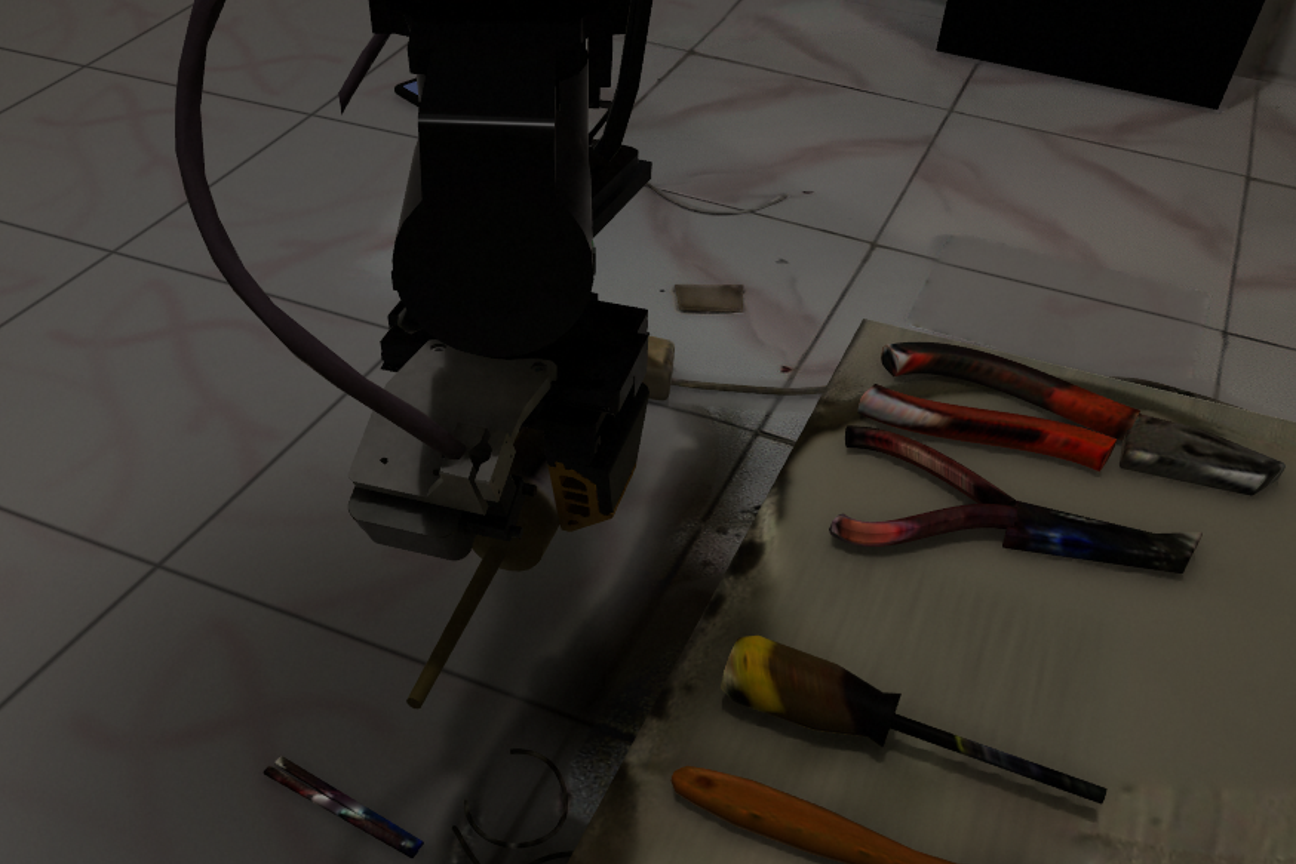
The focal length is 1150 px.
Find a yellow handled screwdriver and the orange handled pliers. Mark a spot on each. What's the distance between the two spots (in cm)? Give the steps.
Yellow handled screwdriver: at (752, 676), depth ≈ 43.5 cm
Orange handled pliers: at (1189, 449), depth ≈ 56.5 cm
Gap in the image plane ≈ 25.3 cm
Depth gap = 56.5 − 43.5 = 13.0 cm
Total distance = √(gap in the image plane² + depth gap²) = √(25.3² + 13.0²) = 28.4 cm
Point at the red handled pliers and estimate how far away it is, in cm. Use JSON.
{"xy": [1148, 549], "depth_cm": 51.0}
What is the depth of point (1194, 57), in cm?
127.9
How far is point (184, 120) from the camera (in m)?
0.318
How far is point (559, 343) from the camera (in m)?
0.429
